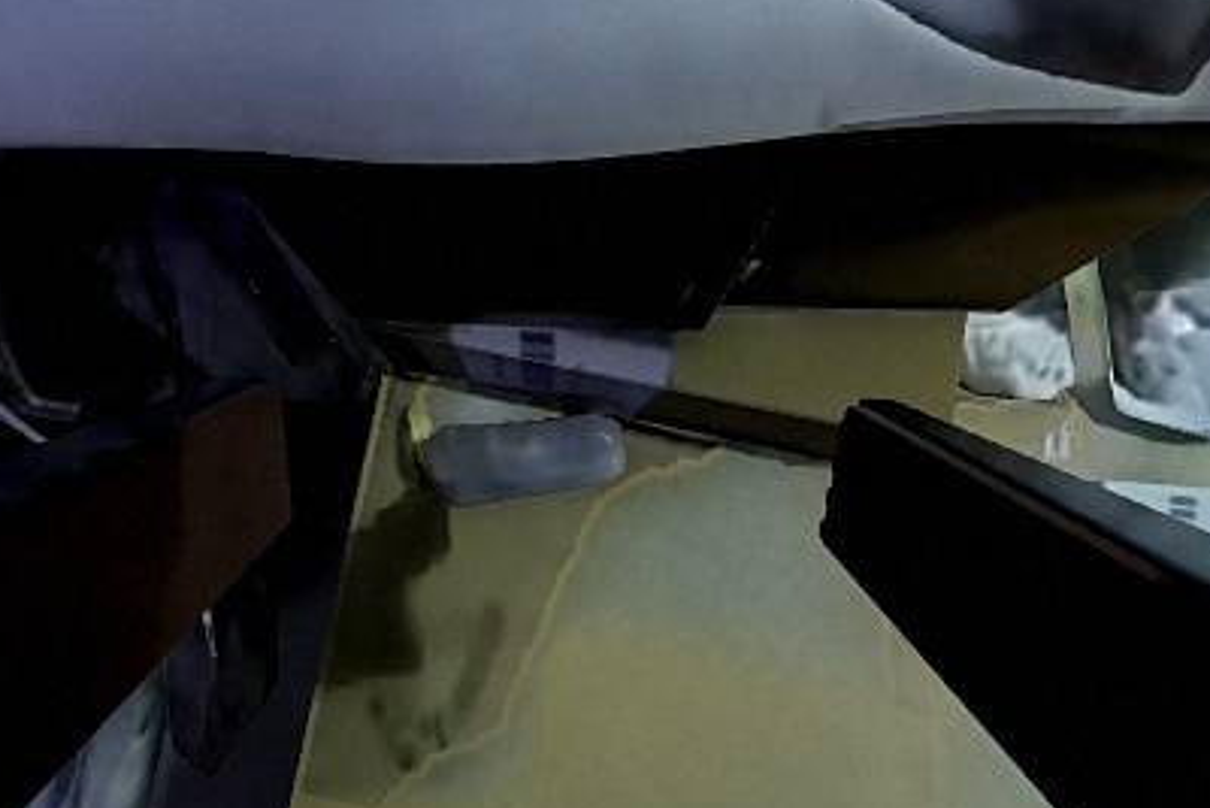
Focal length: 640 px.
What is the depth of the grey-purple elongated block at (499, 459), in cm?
20.6
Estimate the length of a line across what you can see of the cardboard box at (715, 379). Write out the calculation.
True span ≈ 17.1 cm
Edges: (396, 368), (958, 388)
Span in pixels = sqrt((958 - 396)^2 + (388 - 368)^2) = 562 px
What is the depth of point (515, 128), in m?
0.09
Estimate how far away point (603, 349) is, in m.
0.18
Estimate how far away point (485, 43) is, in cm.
8.7
